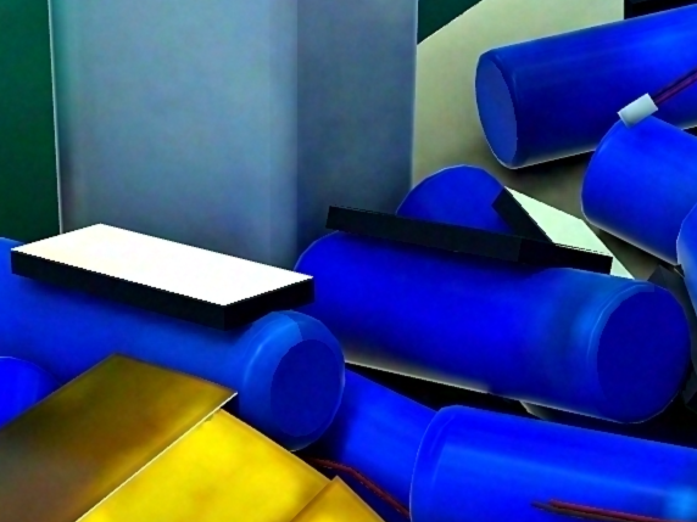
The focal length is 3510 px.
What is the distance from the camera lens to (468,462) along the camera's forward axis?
0.451 metres

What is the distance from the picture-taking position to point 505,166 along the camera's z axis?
56.2 cm

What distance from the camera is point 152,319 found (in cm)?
48.7

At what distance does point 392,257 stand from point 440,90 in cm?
8.0

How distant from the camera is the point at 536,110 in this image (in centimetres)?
55.1

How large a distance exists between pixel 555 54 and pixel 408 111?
3.6 centimetres

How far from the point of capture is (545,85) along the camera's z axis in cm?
55.2

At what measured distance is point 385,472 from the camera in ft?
1.591

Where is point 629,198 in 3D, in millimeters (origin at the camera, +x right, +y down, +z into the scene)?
(43, -9, 537)

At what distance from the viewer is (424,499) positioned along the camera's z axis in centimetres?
45.2

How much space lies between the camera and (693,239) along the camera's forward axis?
0.506m

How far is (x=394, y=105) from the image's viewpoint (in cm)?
52.6

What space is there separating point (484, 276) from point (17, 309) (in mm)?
68

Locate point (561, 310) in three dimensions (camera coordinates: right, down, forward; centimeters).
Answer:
(2.9, 0.7, 47.5)

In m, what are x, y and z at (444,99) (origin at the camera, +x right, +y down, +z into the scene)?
(0.016, -0.027, 0.579)

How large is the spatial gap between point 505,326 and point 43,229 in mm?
127
